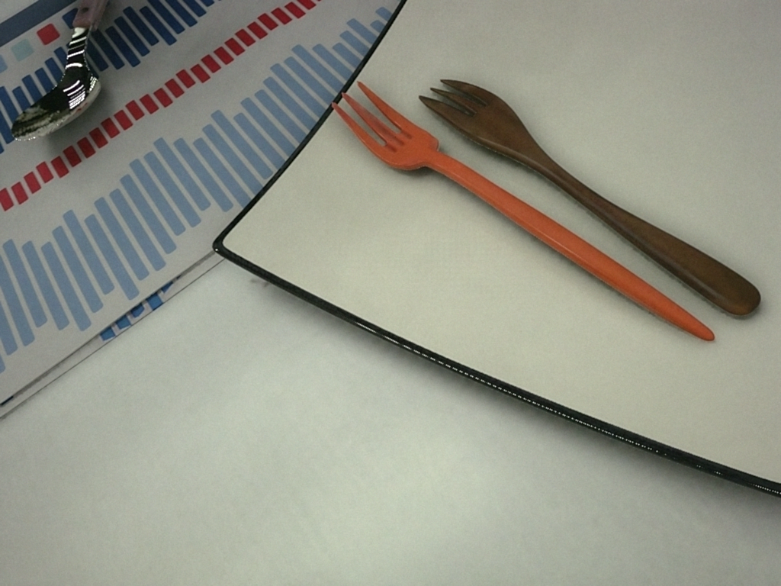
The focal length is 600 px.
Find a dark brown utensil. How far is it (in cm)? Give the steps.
Location: (511, 143)
Endpoints: (441, 89), (759, 303)
Size in pixels = √((759 - 441)² + (303 - 89)²) = 383 px
Real size ≈ 15.3 cm
Distance from the camera = focal length · real size / size in pixels = 600 · 15.3 / 383 = 24.0 cm
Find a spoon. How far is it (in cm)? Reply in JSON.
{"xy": [66, 105], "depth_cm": 33.9}
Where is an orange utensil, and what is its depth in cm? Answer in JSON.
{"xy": [414, 153], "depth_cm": 25.8}
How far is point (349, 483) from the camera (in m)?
0.22
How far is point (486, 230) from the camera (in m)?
0.24
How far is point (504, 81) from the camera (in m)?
0.28
